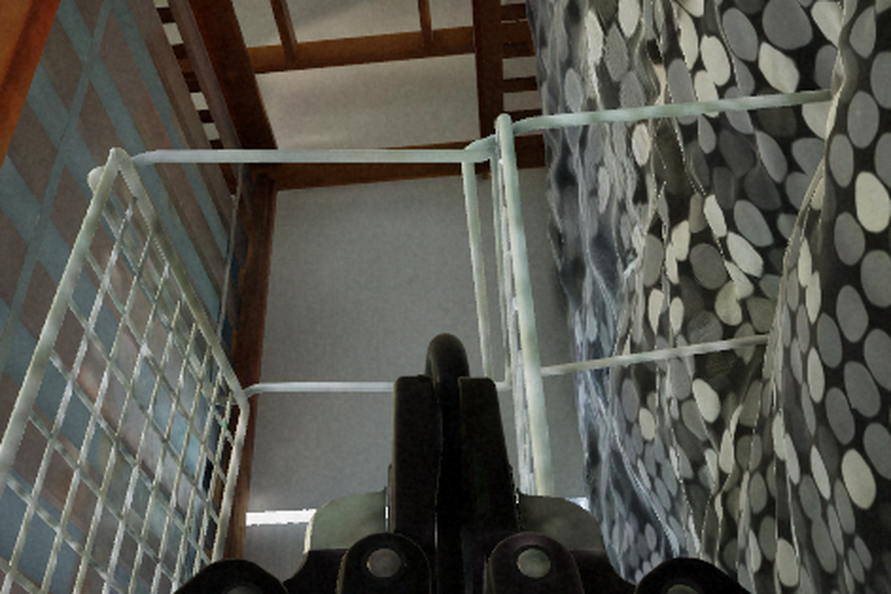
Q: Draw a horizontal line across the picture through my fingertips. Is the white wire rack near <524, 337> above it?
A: Yes.
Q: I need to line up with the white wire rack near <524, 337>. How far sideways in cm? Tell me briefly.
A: 3.7 cm to the right, more or less.
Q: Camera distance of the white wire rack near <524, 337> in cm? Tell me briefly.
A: Around 33.5 cm.
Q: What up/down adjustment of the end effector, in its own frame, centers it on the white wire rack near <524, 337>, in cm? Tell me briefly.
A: Go 8.6 cm down.
